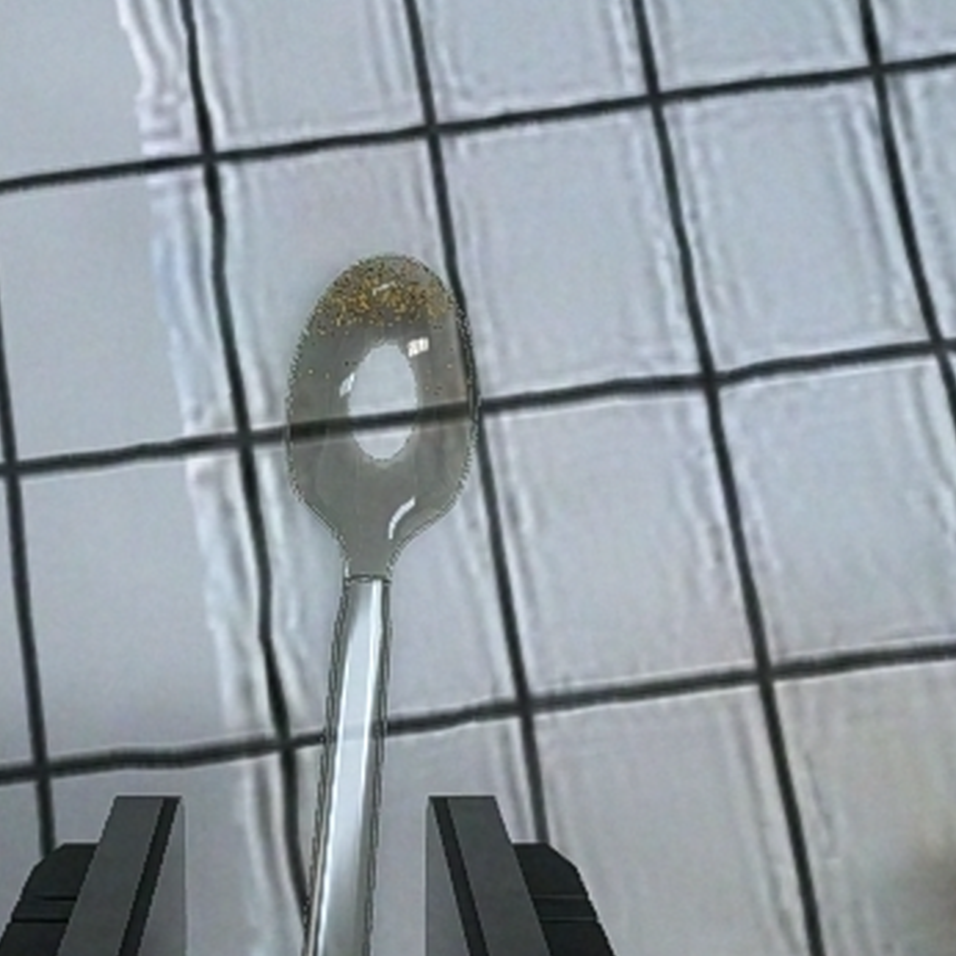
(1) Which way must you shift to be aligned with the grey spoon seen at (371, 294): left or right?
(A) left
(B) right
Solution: B
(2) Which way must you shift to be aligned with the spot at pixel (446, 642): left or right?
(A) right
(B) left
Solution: A
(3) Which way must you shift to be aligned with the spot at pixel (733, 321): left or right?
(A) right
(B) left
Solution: A
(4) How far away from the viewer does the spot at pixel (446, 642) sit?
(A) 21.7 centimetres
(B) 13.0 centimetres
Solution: A
